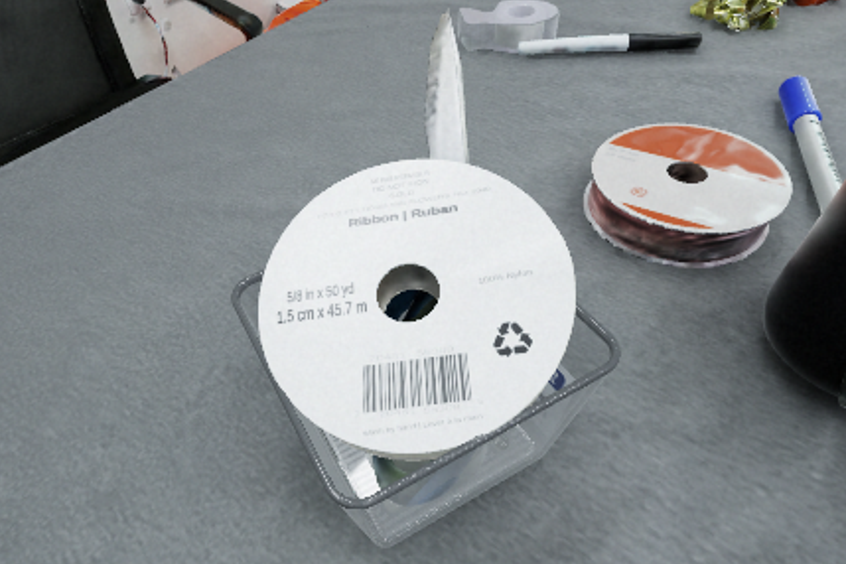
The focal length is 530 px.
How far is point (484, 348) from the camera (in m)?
0.15
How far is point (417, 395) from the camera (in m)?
0.15
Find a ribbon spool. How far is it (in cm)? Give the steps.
Pixel: (462, 233)
Endpoints: (274, 377), (560, 234)
Span in pixels = sqrt((560 - 274)**2 + (377 - 234)**2) = 320 px
Actual span ~ 9.8 cm
Depth = focal length * actual span / span in pixels = 530 * 9.8 / 320 = 16.2 cm
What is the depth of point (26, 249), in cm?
34.5
